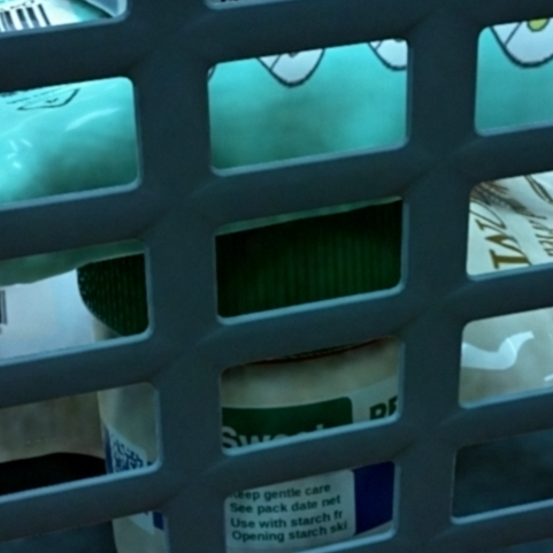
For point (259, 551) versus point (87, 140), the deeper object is point (259, 551).
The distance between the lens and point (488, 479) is 13 inches.
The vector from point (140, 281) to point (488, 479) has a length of 4 inches.
